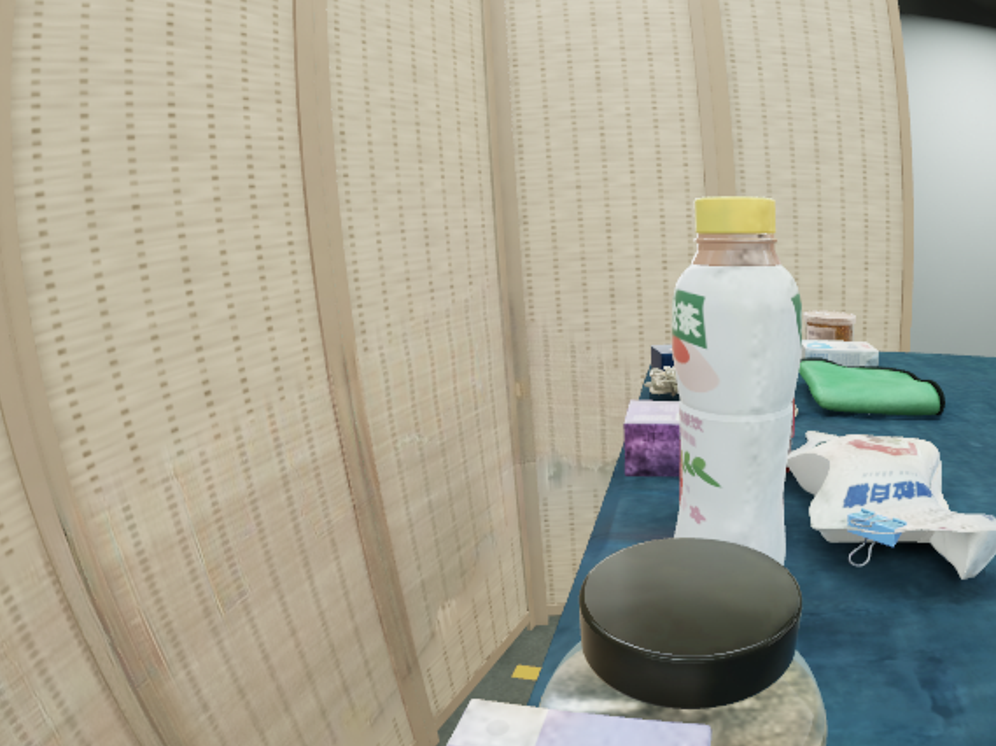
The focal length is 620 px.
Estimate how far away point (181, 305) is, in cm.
64.4
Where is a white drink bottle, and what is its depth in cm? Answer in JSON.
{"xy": [750, 405], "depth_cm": 27.6}
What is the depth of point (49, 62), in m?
0.41
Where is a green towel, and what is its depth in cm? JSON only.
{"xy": [841, 396], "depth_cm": 62.2}
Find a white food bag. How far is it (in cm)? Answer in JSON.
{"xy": [835, 464], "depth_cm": 38.2}
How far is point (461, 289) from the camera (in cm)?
118.4
